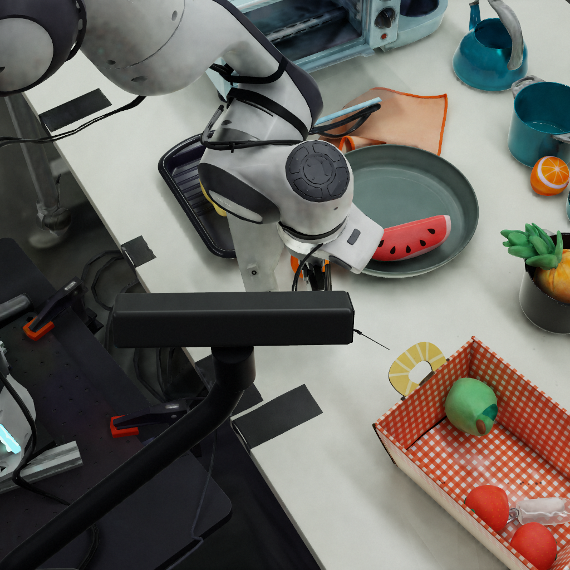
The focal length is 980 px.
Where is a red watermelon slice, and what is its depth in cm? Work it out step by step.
Location: (419, 244)
Endpoints: (406, 222), (415, 257)
Apparent size = √((415 − 406)² + (257 − 222)²) = 36 px
Actual size ≈ 5.2 cm
Depth = focal length × actual size ÷ apparent size = 980 × 5.2 ÷ 36 = 141.6 cm
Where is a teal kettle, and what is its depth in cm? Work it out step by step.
Location: (501, 58)
Endpoints: (458, 45), (526, 45)
Apparent size = 526 − 458 = 68 px
Actual size ≈ 11.0 cm
Depth = focal length × actual size ÷ apparent size = 980 × 11.0 ÷ 68 = 158.5 cm
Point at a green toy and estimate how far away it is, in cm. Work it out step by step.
Location: (466, 412)
Endpoints: (462, 431), (481, 381)
Apparent size = √((481 − 462)² + (431 − 381)²) = 53 px
Actual size ≈ 6.6 cm
Depth = focal length × actual size ÷ apparent size = 980 × 6.6 ÷ 53 = 122.0 cm
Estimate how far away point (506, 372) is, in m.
1.19
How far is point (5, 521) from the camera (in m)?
1.22
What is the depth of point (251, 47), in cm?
102.6
